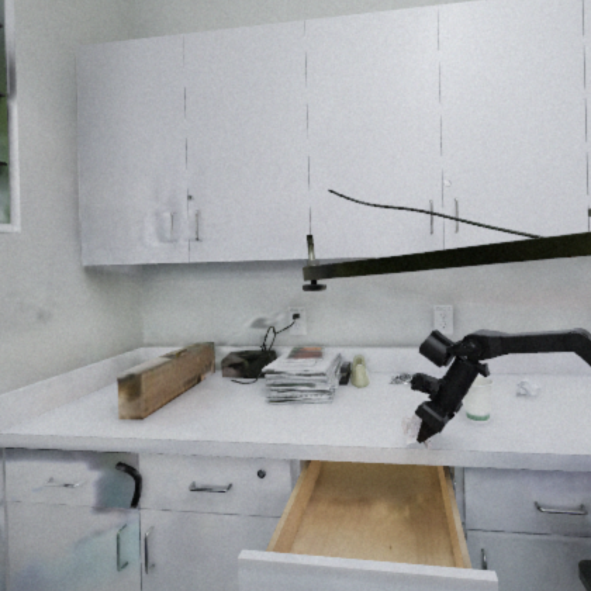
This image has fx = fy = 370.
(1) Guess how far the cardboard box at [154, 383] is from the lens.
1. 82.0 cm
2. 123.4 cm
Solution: 2
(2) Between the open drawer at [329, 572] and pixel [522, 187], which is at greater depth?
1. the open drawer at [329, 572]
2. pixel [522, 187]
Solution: 2
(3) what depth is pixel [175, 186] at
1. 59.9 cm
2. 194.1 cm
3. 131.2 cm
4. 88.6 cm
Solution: 3
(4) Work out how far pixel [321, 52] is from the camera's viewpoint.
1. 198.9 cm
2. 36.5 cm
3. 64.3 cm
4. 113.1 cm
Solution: 4
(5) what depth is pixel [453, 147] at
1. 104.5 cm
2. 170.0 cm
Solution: 1
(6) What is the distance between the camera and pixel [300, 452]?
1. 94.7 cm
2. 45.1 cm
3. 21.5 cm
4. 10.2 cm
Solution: 1
